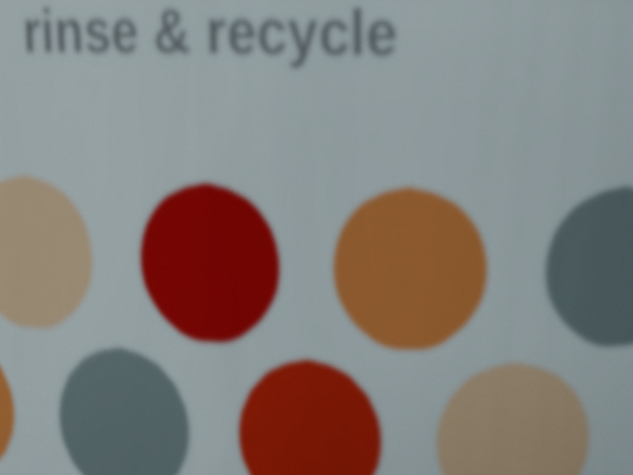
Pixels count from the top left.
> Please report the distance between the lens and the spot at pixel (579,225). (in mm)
Close to 44 millimeters.
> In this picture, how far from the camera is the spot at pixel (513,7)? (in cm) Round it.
The depth is 4 centimeters.
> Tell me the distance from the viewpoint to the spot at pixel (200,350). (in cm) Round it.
Its depth is about 5 centimeters.
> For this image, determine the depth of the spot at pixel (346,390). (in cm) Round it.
The depth is 4 centimeters.
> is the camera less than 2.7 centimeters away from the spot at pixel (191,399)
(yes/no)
No.
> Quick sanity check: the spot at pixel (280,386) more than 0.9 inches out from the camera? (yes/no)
Yes.
